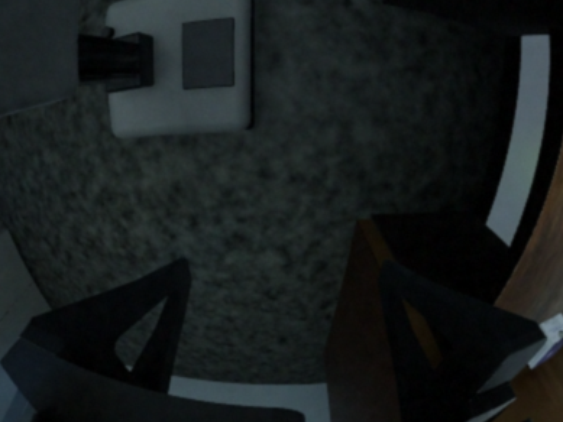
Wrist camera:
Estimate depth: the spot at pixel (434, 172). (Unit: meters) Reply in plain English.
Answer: Looks like 0.956 m.
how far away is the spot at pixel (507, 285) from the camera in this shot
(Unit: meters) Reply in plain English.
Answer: Approximately 0.260 m.
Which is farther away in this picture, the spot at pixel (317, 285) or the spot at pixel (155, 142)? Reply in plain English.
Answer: The spot at pixel (317, 285) sits farther back.
